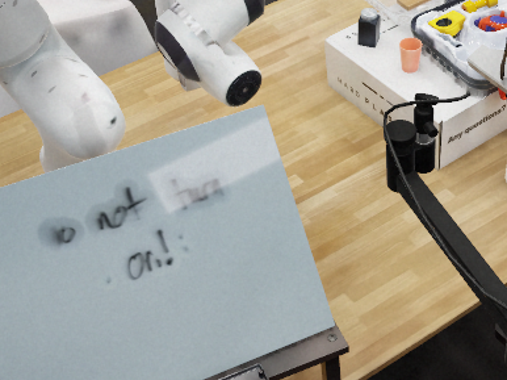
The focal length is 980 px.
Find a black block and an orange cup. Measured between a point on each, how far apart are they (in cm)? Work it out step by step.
Black block: pixel (367, 36), depth ≈ 182.1 cm
Orange cup: pixel (410, 47), depth ≈ 178.3 cm
Offset across the image ≈ 8.5 cm
Depth offset = 182.1 - 178.3 = 3.8 cm
Total distance = sqrt(offset across the image^2 + depth offset^2) = sqrt(8.5^2 + 3.8^2) = 9.3 cm
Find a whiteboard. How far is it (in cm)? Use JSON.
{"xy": [164, 229], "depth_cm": 119.1}
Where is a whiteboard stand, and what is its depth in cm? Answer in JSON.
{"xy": [310, 349], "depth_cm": 126.0}
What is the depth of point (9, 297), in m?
1.13
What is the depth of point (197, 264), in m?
1.21
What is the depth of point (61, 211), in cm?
114.5
